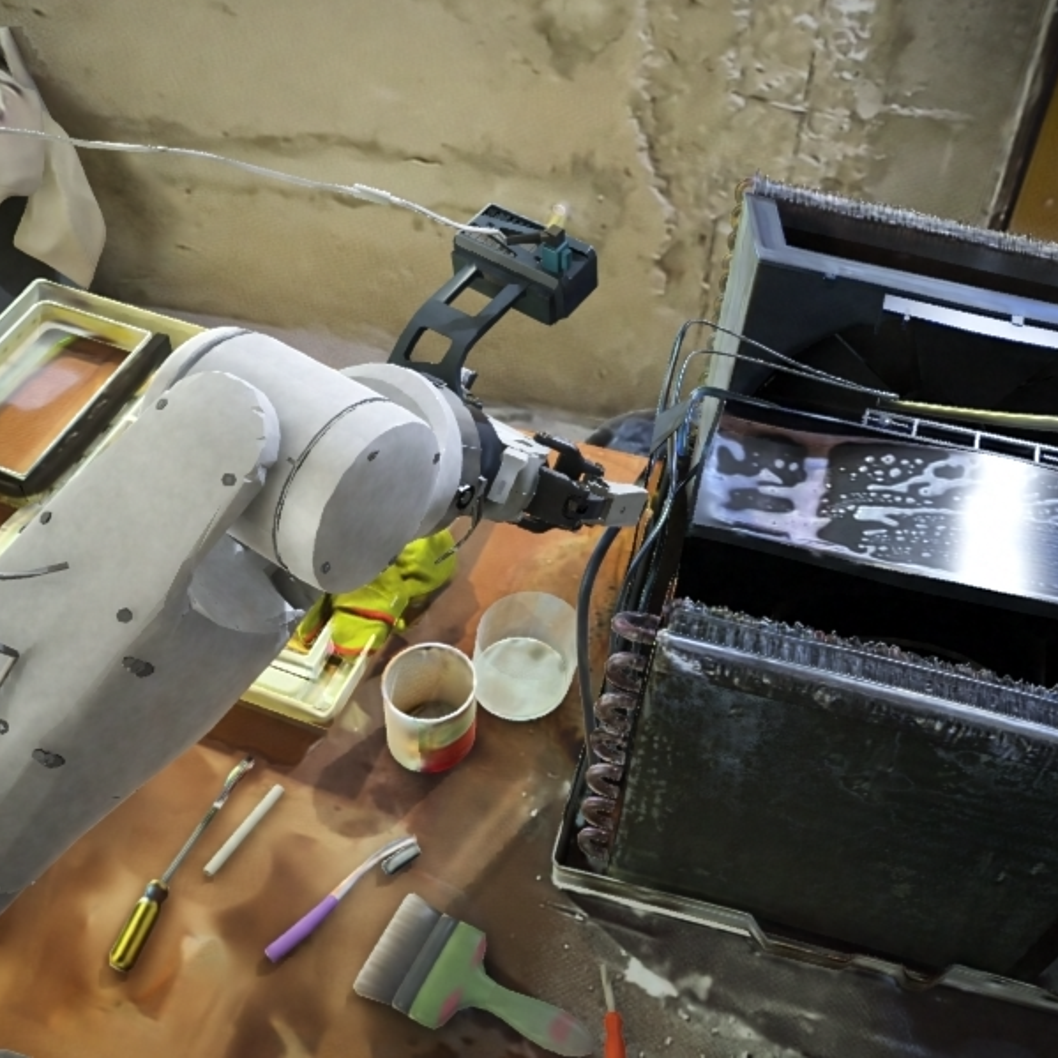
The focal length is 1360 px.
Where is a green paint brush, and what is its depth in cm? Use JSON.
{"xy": [417, 938], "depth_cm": 101.1}
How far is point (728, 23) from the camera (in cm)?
183.8
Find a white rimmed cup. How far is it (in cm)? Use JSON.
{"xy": [415, 677], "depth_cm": 113.5}
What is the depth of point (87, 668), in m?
0.482
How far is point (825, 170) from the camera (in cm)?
197.2
